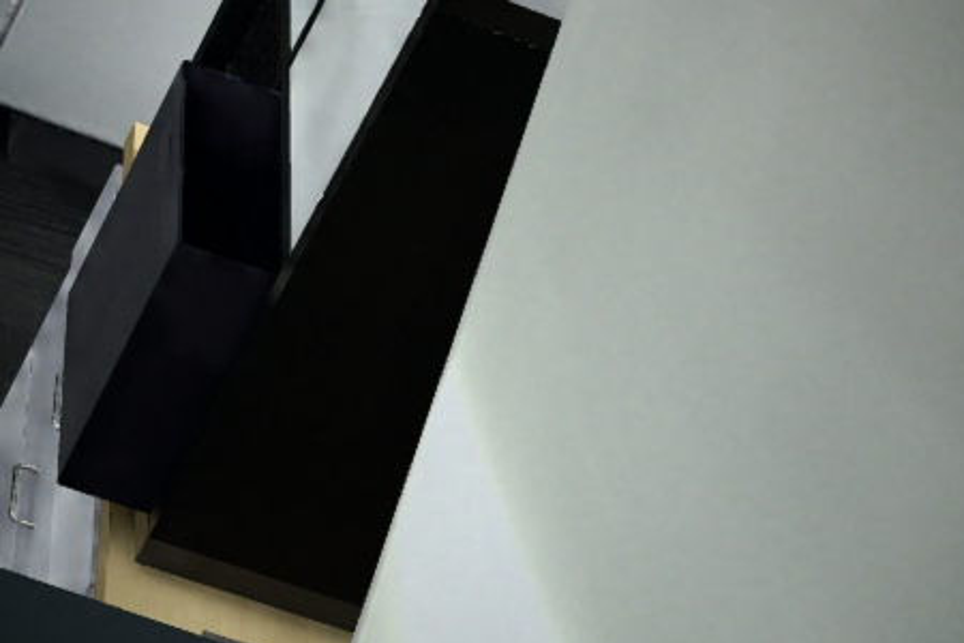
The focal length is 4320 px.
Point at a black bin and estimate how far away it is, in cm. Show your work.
Pixel: (189, 170)
Edges: (72, 488), (269, 88)
Size in the image = sqrt((269 - 72)^2 + (488 - 88)^2) = 446 px
Actual size: about 47.3 cm
Distance from the camera = focal length * actual size / size in the image = 4320 * 47.3 / 446 = 458.2 cm
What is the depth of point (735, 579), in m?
2.791
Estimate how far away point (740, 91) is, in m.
3.117
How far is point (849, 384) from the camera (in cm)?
272.3
